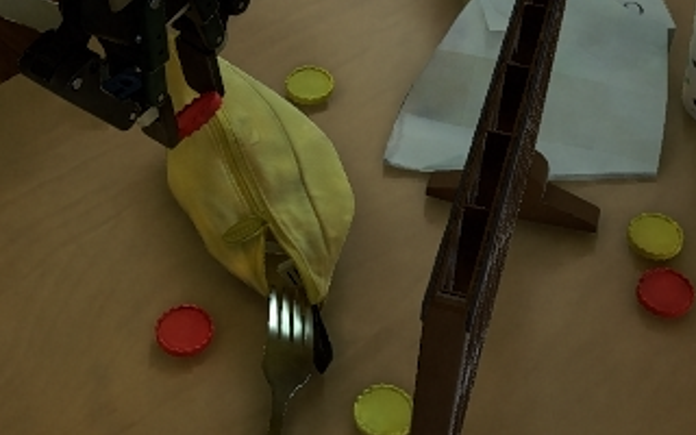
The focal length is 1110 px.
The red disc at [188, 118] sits 55 cm from the camera.
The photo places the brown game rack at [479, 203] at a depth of 40 cm.
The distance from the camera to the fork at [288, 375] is 57 cm.
